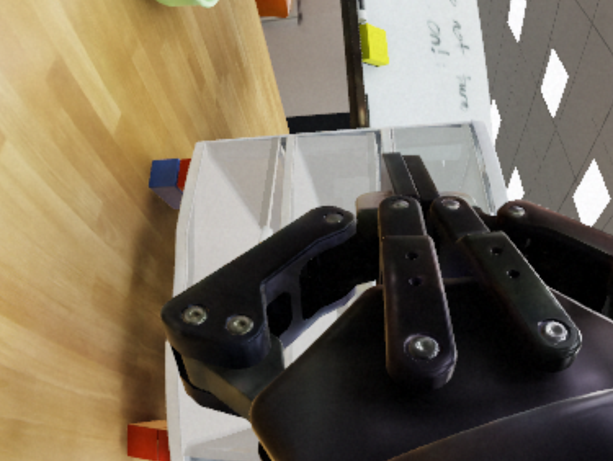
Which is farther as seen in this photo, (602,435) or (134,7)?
(134,7)

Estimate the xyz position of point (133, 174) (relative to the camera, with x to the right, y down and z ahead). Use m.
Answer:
(-0.153, -0.046, 0.376)

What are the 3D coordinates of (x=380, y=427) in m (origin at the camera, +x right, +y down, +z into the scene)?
(0.012, 0.033, 0.069)

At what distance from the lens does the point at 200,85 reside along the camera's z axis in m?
0.541

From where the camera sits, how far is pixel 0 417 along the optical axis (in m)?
0.201

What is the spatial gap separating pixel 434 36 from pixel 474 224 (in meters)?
0.633

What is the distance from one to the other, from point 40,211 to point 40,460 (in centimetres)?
16.0

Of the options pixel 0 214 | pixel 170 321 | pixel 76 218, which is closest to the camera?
pixel 170 321

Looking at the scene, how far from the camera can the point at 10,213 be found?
0.738ft

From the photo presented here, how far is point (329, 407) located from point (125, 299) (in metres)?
0.323

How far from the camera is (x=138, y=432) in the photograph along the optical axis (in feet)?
1.093

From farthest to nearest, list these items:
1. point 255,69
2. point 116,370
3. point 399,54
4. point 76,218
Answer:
point 255,69 > point 399,54 > point 116,370 > point 76,218

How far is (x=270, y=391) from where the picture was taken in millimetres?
77

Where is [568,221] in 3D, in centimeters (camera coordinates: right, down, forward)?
(7.2, 0.0, 11.1)

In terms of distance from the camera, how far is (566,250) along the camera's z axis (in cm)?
10.6

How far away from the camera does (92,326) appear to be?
305mm

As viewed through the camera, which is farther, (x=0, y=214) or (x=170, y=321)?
(x=0, y=214)

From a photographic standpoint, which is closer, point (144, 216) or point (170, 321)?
point (170, 321)

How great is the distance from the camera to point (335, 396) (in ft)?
0.247

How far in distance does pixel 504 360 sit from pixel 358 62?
514mm

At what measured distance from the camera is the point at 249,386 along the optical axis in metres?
0.084

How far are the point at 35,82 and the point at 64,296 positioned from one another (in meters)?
0.142

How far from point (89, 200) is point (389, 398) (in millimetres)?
296
